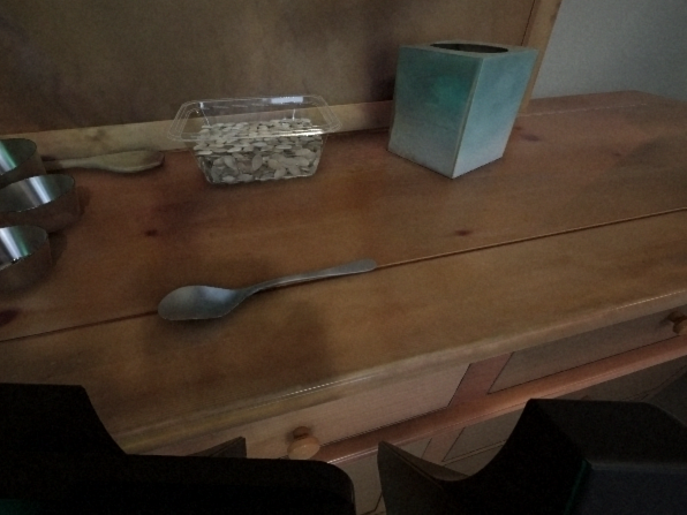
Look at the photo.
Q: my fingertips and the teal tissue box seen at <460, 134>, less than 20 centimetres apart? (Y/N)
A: N
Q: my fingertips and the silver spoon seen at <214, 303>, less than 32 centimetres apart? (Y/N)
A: Y
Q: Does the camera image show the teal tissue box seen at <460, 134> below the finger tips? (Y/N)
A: N
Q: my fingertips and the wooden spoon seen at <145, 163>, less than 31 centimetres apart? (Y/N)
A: N
